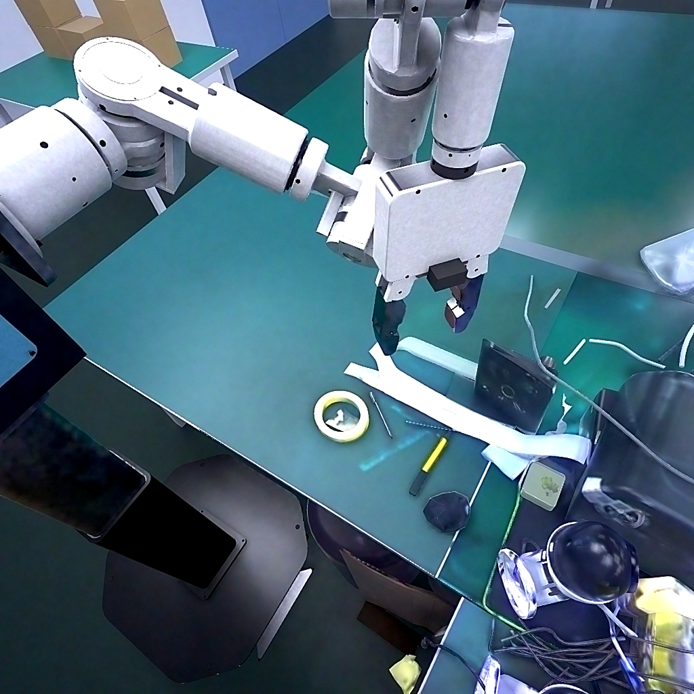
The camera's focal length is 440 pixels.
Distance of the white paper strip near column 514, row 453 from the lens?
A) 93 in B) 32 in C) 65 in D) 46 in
B)
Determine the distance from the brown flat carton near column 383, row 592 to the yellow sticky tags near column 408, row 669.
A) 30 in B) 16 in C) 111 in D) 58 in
B)
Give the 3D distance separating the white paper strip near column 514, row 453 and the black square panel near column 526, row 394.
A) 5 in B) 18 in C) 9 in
A)
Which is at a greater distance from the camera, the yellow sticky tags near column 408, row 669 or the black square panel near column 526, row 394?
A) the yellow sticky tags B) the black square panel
B)
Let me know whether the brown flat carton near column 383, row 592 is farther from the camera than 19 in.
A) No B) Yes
B)
